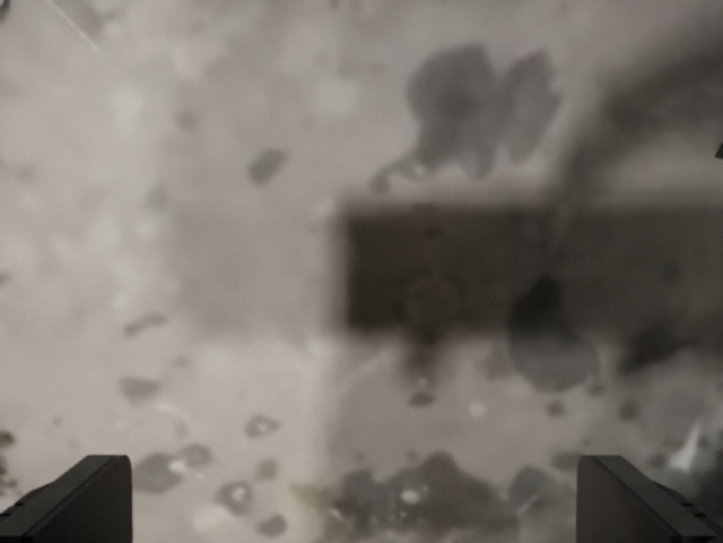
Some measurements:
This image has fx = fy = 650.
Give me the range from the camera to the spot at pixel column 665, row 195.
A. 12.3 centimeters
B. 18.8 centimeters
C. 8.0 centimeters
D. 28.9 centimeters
D
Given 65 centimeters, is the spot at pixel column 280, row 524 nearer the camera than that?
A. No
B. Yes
B
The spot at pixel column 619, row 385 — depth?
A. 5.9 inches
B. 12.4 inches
B
